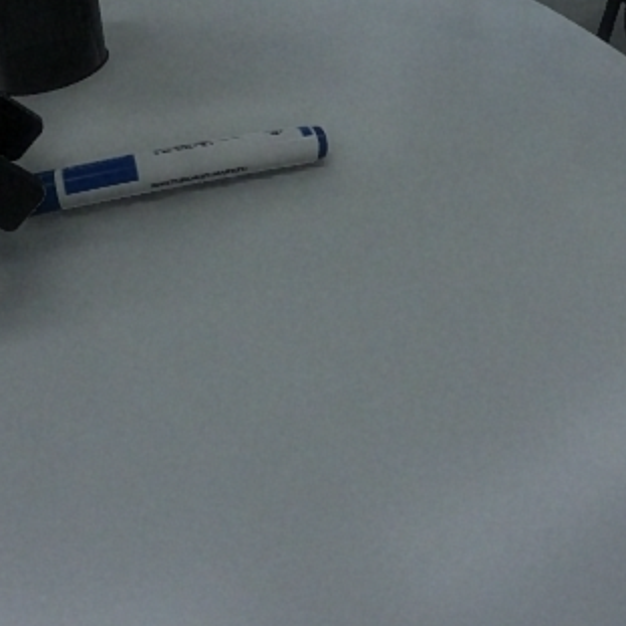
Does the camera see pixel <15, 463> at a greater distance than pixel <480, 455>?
no
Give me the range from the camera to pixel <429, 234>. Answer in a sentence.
It's about 17.2 cm away.
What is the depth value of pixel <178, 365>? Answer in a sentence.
The depth is 12.4 cm.
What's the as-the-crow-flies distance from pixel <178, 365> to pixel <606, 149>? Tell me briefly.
Around 29.2 cm.
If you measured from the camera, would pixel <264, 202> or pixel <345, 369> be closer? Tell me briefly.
Going with pixel <345, 369>.
